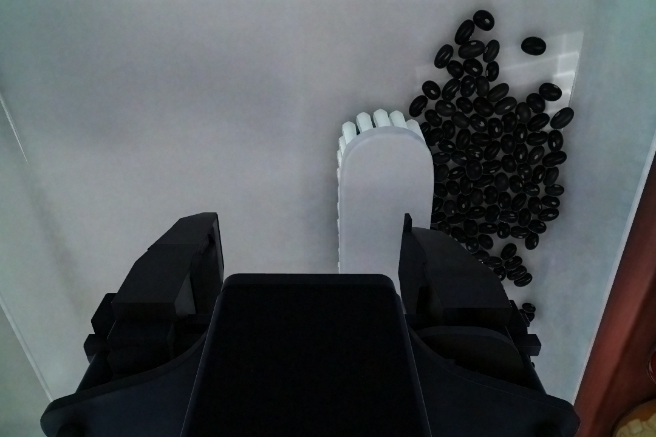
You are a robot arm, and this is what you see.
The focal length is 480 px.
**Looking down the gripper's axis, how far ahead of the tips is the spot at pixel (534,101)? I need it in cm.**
About 6.4 centimetres along the axis.

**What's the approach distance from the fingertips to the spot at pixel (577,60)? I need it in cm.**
Around 6.9 centimetres to go.

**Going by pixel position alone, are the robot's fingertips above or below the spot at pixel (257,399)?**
The robot's fingertips appear above the spot at pixel (257,399) in the 2D image.

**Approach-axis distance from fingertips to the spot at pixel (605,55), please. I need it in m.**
Approximately 0.063 metres.

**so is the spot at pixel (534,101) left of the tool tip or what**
no

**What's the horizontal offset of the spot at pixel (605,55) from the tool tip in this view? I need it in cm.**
10.6 centimetres to the right, more or less.

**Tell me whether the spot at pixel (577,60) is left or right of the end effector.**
The answer is right.

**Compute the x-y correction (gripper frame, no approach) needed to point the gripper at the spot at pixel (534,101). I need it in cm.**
In gripper coordinates, pointing the fingers straight at the spot at pixel (534,101) calls for a shift of 8.5 centimetres to the right and 2.5 centimetres up.

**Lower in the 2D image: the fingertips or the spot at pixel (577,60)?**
The fingertips are lower in the 2D image.

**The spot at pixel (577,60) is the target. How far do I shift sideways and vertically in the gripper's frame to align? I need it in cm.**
You'd move 10.0 centimetres to the right and 3.9 centimetres up.

